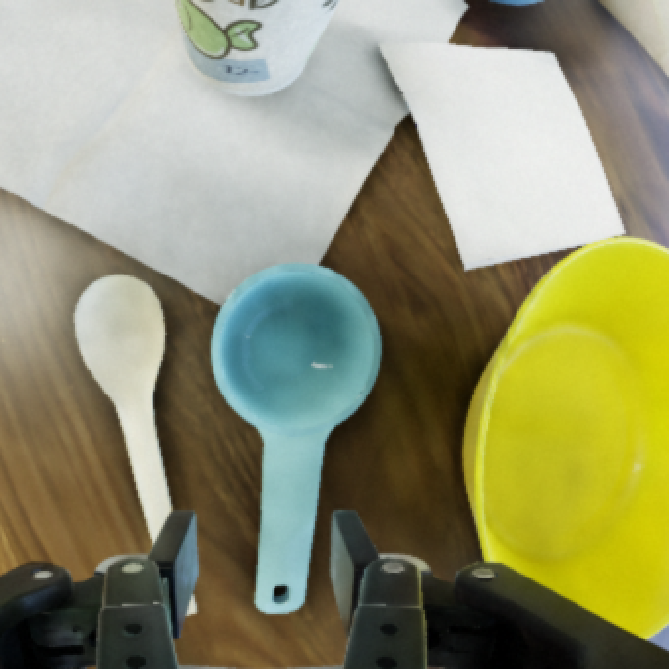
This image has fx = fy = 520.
Is the teal scoop at <266, 329> inside 20 cm of the manipulator's finger tips? (Y/N)
Answer: Y
How far should the end effector advance along its axis to be level with the yellow bowl at <608, 431>? Tell me briefly.
Answer: Something like 8.4 cm.
gripper cam: up or down to line up with the cream spoon at <119, 329>? Tell me briefly.
Answer: Direction: up.
Relative to my gripper, is the cream spoon at <119, 329> on the left or the right? Tell me briefly.
Answer: My answer: left.
Vertically, in the tool's frame, how far is it from the tool tip's line to the yellow bowl at <608, 431>? Tell me briefly.
Answer: 1.0 cm up relative to the gripper axis.
how far is the white napkin at <498, 130> off the gripper centerline, left or right? Tell me briefly.
Answer: Approximately 12.3 cm to the right.
